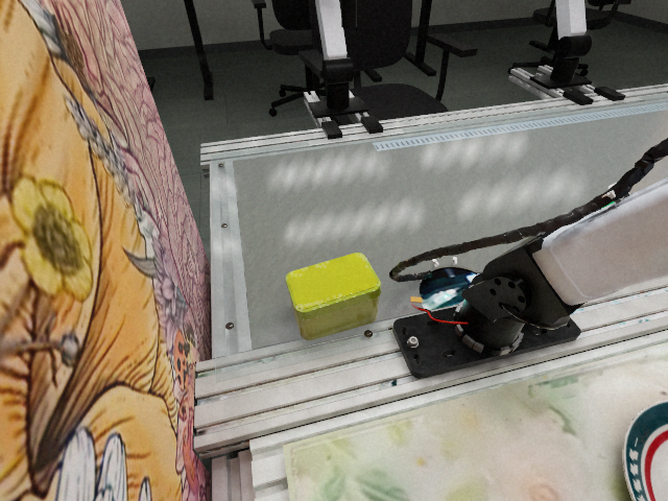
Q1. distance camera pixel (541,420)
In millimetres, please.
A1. About 347 mm

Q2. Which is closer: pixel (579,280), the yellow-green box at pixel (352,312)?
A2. Pixel (579,280)

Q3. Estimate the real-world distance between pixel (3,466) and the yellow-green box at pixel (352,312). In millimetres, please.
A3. About 307 mm

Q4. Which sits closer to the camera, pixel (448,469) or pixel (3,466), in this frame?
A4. Pixel (3,466)

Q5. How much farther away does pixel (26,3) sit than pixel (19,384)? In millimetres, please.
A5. About 51 mm

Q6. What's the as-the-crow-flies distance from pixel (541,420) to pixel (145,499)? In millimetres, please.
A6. About 332 mm

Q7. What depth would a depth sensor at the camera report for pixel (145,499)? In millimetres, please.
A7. About 224 mm

